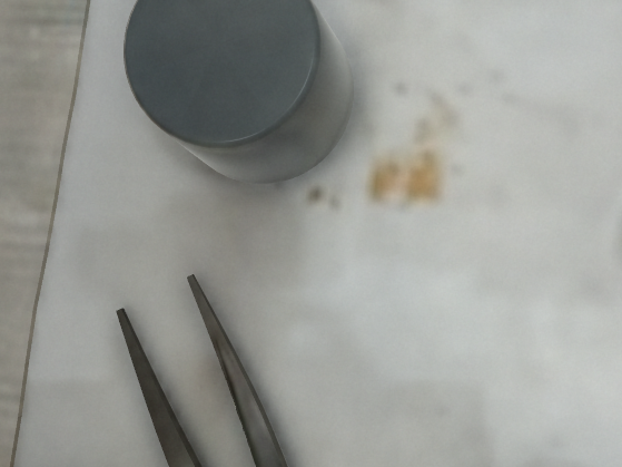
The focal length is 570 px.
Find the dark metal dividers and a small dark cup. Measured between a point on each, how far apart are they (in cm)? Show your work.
Dark metal dividers: pixel (249, 414), depth ~ 18.0 cm
Small dark cup: pixel (270, 70), depth ~ 14.1 cm
Gap in the image plane ~ 9.8 cm
Depth gap = 18.0 - 14.1 = 3.9 cm
Distance = sqrt(gap in the image plane**2 + depth gap**2) = sqrt(9.8**2 + 3.9**2) = 10.5 cm
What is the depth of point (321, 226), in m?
0.18
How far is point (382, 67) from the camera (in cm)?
18.4
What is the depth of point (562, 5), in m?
0.18
